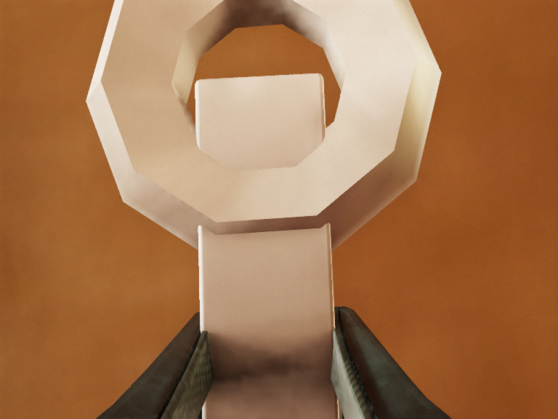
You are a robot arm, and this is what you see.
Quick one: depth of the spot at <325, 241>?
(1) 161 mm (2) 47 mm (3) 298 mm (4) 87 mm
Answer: (4) 87 mm
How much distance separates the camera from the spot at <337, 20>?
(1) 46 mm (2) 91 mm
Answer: (2) 91 mm
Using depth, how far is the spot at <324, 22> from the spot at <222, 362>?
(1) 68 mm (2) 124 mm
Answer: (1) 68 mm
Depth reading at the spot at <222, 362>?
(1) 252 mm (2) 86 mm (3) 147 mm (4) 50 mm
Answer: (2) 86 mm
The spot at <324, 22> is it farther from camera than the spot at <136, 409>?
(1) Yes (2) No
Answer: (1) Yes
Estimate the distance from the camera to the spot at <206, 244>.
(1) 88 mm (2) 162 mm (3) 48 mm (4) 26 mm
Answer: (1) 88 mm
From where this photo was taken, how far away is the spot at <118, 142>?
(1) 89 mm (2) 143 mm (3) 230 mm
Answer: (1) 89 mm
